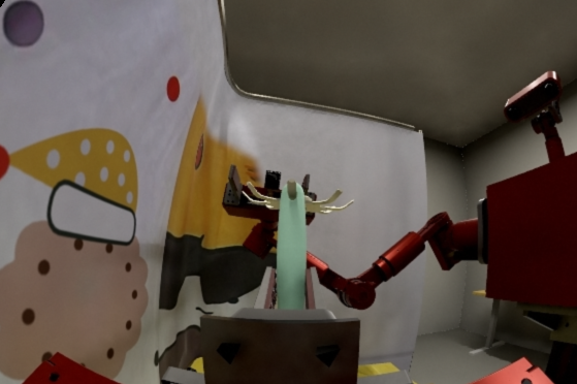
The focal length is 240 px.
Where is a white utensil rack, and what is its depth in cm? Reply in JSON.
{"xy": [308, 203], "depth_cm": 20.0}
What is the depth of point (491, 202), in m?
0.370
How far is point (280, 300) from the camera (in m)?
0.144
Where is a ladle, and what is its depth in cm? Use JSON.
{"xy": [293, 255], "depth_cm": 15.7}
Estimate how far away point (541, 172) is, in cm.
25.0
